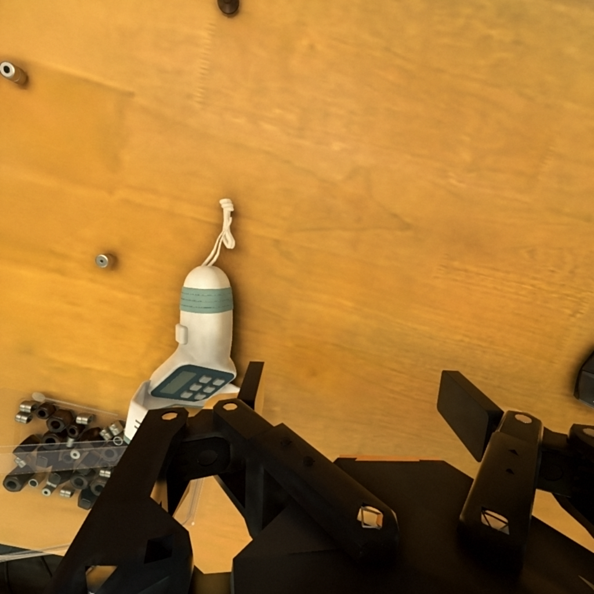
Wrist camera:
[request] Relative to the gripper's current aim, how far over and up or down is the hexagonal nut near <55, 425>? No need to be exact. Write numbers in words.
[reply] Left: twenty-four centimetres, down: ten centimetres.
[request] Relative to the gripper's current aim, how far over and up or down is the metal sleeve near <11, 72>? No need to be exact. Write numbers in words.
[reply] Left: twenty-three centimetres, up: eighteen centimetres.
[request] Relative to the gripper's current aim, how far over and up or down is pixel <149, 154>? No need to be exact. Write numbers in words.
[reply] Left: fourteen centimetres, up: thirteen centimetres.
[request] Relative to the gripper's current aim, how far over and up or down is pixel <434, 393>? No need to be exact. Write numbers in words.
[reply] Right: ten centimetres, down: eight centimetres.
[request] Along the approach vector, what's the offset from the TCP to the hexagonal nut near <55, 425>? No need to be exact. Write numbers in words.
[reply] Ten centimetres.
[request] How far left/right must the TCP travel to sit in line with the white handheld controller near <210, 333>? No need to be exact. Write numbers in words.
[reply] Left: nine centimetres.
